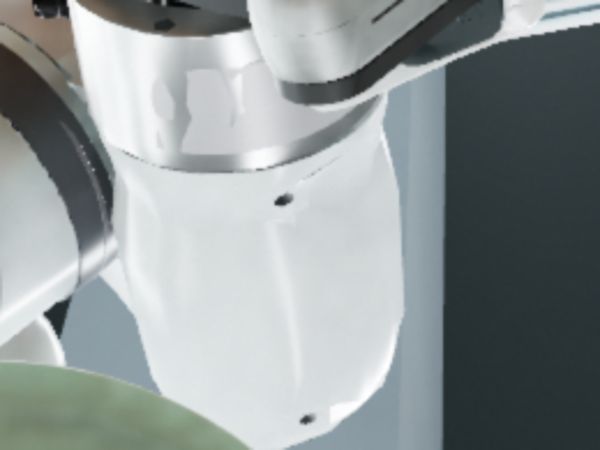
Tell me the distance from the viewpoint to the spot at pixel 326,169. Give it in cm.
55.8
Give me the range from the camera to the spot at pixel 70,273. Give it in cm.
62.3
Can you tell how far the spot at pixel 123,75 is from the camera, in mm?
537
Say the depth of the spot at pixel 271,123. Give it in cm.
53.8
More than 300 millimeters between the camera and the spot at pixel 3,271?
Yes
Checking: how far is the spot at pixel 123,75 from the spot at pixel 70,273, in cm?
10.6
